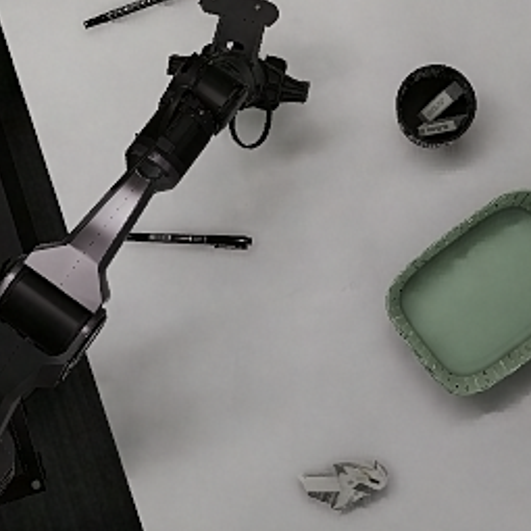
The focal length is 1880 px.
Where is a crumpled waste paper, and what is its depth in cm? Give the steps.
Pixel: (350, 482)
Opposite edges: (310, 495), (384, 470)
Size in pixels = sqrt((384 - 310)^2 + (495 - 470)^2) = 78 px
True size: about 8.4 cm
Depth = focal length * true size / size in pixels = 1880 * 8.4 / 78 = 202.5 cm
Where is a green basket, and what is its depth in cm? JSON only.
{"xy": [507, 277], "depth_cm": 203.1}
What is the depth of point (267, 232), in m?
2.060
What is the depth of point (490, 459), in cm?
201.6
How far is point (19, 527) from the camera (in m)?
2.785
